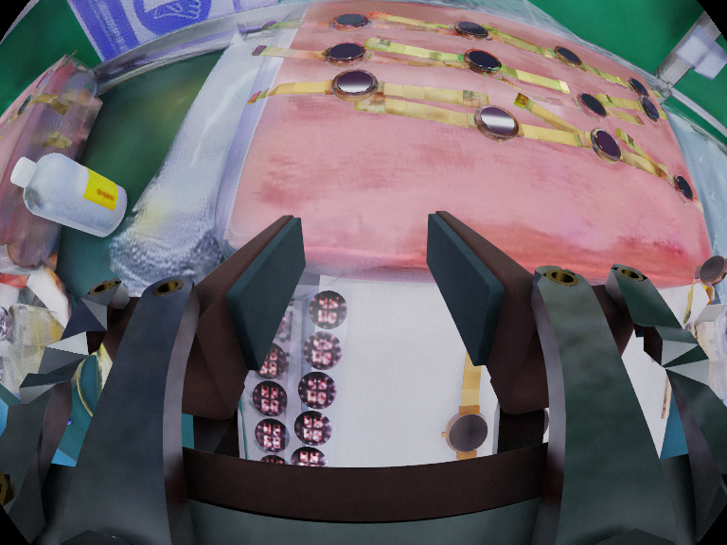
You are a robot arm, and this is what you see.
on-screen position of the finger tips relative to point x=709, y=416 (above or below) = above
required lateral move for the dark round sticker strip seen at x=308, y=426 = left
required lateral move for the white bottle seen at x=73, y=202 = left
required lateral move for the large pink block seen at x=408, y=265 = right
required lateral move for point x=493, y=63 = right
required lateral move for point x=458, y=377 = right
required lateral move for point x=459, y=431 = right
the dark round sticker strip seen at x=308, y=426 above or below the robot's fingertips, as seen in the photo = below
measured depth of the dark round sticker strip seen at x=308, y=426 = 22.3 centimeters
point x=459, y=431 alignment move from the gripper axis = right by 7.8 centimeters and down by 17.2 centimeters
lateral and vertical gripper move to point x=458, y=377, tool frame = right by 7.9 centimeters and down by 14.2 centimeters
